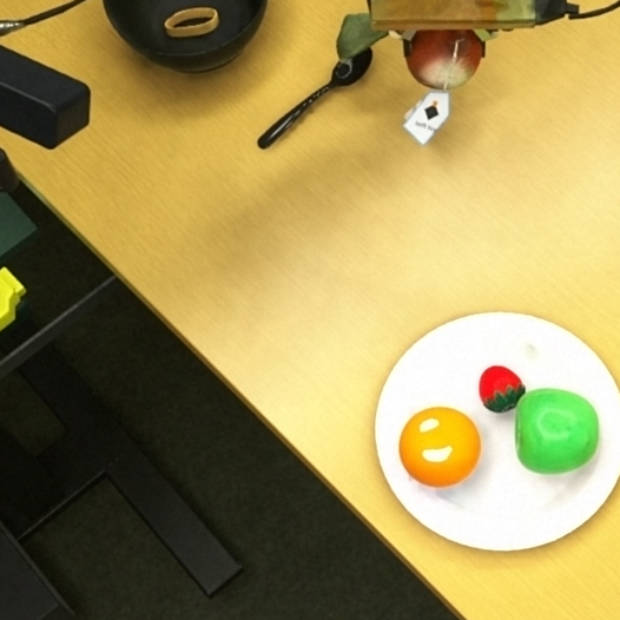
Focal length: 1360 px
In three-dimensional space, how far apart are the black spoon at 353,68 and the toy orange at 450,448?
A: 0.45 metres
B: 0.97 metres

A: 0.45 metres

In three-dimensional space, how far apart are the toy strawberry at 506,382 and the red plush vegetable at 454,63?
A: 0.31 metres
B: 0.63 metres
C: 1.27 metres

A: 0.31 metres

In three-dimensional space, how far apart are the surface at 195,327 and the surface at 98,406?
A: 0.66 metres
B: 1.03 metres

B: 1.03 metres

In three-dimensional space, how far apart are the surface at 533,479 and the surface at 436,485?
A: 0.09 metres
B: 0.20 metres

A: 0.09 metres

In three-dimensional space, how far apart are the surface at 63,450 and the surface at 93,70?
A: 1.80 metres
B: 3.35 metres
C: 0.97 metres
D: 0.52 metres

C: 0.97 metres

